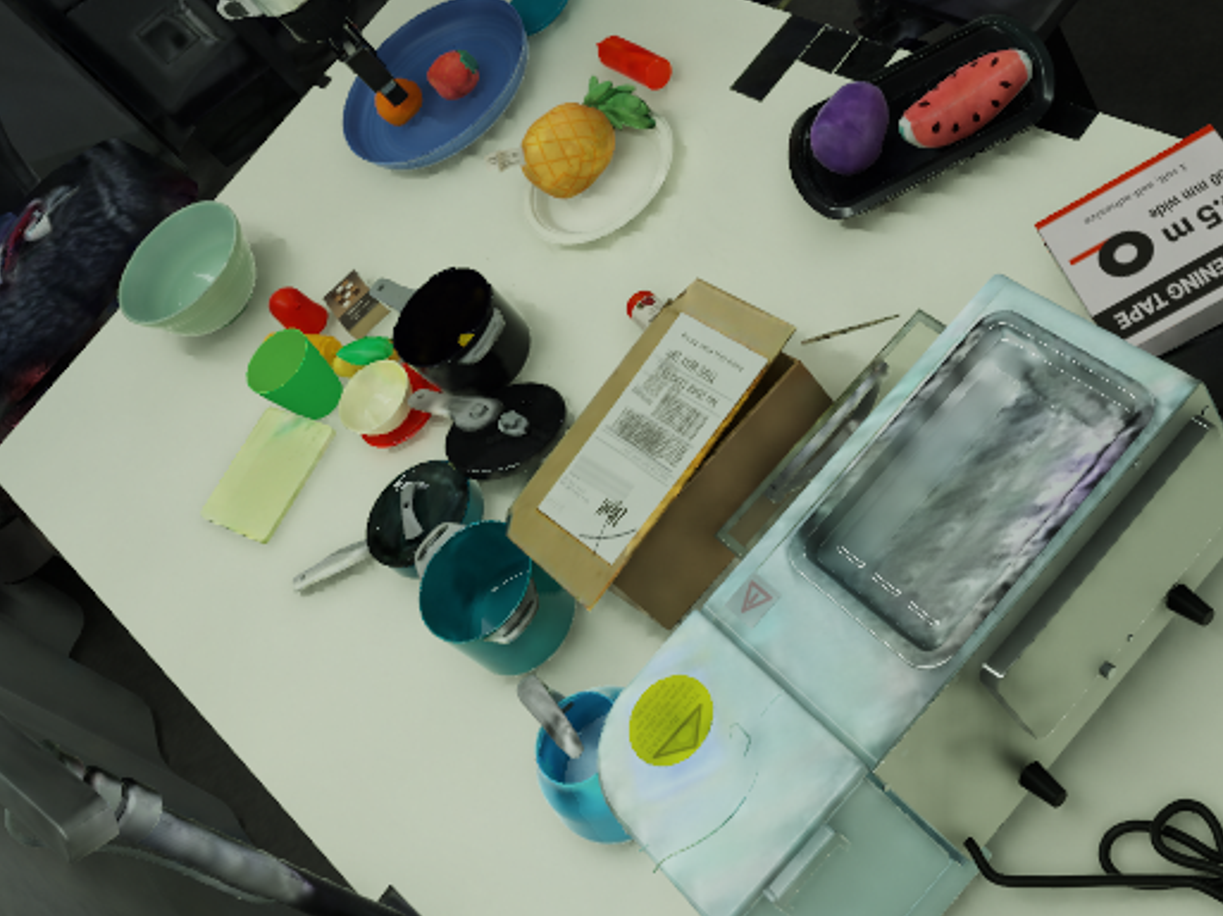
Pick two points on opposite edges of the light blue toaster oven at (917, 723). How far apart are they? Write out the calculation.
Real span: about 41.3 cm
Opposite edges: (634, 839), (1208, 605)
Span in pixels = sqrt((1208 - 634)^2 + (839 - 605)^2) = 620 px
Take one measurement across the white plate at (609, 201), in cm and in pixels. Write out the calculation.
Real span: about 17.0 cm
Opposite edges: (531, 229), (672, 143)
Span in pixels = sqrt((672 - 531)^2 + (229 - 143)^2) = 165 px
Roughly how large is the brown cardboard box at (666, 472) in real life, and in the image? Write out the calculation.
Real span: about 27.6 cm
Opposite edges: (573, 595), (784, 319)
Span in pixels = sqrt((784 - 573)^2 + (595 - 319)^2) = 347 px
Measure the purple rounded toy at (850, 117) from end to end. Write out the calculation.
Real span: about 8.7 cm
Opposite edges: (837, 174), (860, 81)
Span in pixels = sqrt((860 - 837)^2 + (174 - 81)^2) = 96 px
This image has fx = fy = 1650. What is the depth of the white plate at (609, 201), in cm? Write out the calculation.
Distance from the camera = focal length * real span / span in pixels = 1650 * 17.0 / 165 = 170.0 cm
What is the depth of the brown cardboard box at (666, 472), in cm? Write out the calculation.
Distance from the camera = focal length * real span / span in pixels = 1650 * 27.6 / 347 = 131.2 cm
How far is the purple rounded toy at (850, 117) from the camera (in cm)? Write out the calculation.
Distance from the camera = focal length * real span / span in pixels = 1650 * 8.7 / 96 = 149.5 cm
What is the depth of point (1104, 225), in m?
1.317
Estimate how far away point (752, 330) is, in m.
1.351
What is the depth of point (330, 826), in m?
1.423
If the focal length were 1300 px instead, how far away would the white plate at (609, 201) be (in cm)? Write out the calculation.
Distance from the camera = focal length * real span / span in pixels = 1300 * 17.0 / 165 = 133.9 cm
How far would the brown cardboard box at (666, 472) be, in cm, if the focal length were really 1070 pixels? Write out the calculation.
Distance from the camera = focal length * real span / span in pixels = 1070 * 27.6 / 347 = 85.1 cm
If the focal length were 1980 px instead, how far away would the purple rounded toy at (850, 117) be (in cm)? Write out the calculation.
Distance from the camera = focal length * real span / span in pixels = 1980 * 8.7 / 96 = 179.4 cm
